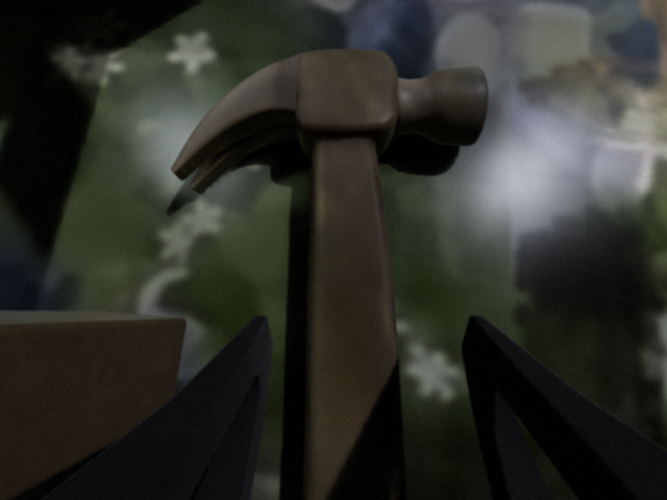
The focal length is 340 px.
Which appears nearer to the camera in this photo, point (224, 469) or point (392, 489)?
point (224, 469)

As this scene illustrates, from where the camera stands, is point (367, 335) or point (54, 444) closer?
point (54, 444)

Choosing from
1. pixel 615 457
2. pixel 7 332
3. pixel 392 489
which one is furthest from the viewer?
pixel 392 489

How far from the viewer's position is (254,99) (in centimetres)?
12.9

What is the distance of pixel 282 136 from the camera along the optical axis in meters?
0.147

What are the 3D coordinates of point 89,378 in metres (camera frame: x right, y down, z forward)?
(-0.062, 0.033, 0.090)

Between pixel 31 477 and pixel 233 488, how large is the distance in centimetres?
4.4

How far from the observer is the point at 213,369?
6.7 centimetres

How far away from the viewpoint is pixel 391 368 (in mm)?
111

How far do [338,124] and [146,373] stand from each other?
10.7cm

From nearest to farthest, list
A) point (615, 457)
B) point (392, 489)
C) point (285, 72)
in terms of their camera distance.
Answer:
point (615, 457) → point (392, 489) → point (285, 72)

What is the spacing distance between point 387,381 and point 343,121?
0.301 feet

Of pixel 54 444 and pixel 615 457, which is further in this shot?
pixel 54 444

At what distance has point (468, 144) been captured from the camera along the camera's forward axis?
0.136 m

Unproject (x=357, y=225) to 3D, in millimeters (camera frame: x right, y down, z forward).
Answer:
(9, -9, 120)

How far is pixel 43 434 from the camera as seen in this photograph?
0.078m

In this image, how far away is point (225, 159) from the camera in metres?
0.143

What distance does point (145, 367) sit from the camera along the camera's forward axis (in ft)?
0.374

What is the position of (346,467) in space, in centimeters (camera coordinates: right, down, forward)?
(0.4, 6.8, 10.6)

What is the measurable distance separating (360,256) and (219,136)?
0.229 ft

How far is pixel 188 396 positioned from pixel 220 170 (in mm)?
108

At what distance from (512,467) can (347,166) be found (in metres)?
0.100

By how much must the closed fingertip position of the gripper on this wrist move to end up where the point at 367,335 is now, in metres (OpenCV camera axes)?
(0.002, 0.006, 0.018)

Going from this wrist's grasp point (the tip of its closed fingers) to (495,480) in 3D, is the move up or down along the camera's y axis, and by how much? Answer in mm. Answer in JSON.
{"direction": "down", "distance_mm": 30}

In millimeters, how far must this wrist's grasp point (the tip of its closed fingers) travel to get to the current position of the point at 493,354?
33

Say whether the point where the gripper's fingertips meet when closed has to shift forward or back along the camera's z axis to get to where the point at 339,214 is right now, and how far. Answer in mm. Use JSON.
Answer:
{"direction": "forward", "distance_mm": 27}

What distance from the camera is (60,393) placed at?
8.2 cm
